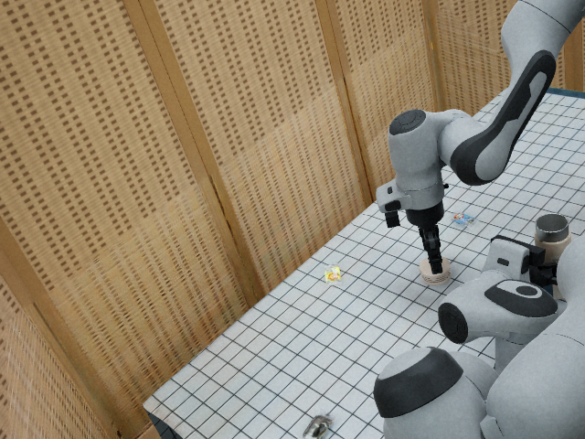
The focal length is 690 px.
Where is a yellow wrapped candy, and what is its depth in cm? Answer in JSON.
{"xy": [333, 275], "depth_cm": 154.8}
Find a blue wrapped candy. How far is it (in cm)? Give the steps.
Position in the image: (456, 218)
Endpoints: (451, 215), (475, 224)
Apparent size = √((475 - 451)² + (224 - 215)²) = 26 px
True size ≈ 6.2 cm
Depth = focal length × true size / apparent size = 690 × 6.2 / 26 = 164.5 cm
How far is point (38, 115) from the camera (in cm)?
138.3
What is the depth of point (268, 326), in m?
1.49
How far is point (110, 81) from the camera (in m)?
1.46
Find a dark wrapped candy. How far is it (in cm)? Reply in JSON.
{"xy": [315, 432], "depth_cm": 122.3}
